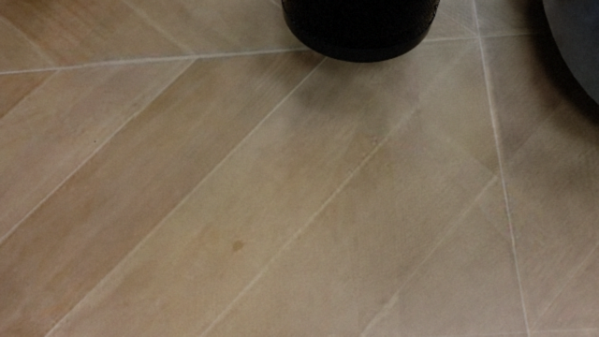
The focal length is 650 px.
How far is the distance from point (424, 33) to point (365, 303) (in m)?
0.327

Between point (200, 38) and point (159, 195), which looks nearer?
point (159, 195)

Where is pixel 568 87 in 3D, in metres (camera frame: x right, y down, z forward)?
(0.358, -0.108, 0.868)

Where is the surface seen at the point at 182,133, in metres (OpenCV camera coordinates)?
(-0.159, -0.048, 0.884)

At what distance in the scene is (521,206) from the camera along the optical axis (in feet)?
2.666

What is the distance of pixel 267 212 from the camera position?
32.84 inches

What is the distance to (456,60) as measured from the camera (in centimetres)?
89.5

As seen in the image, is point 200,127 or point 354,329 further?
point 200,127

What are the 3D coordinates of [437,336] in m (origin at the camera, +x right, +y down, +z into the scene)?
(0.161, 0.196, 0.762)

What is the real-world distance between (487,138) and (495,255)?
15.6cm

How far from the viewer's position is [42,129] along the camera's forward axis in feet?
2.960

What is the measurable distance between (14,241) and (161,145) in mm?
224

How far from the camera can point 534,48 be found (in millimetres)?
893

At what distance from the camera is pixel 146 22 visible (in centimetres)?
95.5

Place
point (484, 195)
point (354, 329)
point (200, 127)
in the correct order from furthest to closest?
point (200, 127) > point (484, 195) > point (354, 329)

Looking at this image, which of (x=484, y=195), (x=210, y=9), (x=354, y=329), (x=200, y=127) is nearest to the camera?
(x=354, y=329)

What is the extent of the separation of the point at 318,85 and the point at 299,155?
4.21 inches

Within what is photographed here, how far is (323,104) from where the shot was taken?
0.885 m

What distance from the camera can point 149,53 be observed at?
3.068 feet

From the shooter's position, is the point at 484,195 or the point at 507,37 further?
the point at 507,37

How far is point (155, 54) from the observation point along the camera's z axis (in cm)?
93.4

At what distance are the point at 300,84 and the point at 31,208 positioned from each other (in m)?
0.395

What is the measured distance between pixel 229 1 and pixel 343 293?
459 mm
